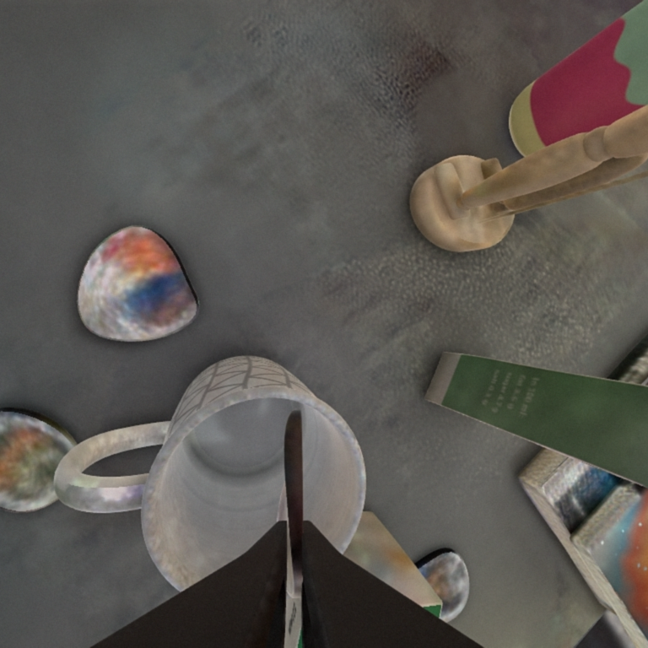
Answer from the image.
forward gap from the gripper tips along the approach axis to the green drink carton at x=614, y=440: 20 mm.
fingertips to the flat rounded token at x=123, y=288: 145 mm.
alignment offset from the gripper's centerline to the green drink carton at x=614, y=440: Right 121 mm / up 24 mm.
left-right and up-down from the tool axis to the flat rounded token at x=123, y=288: Left 92 mm / up 87 mm.
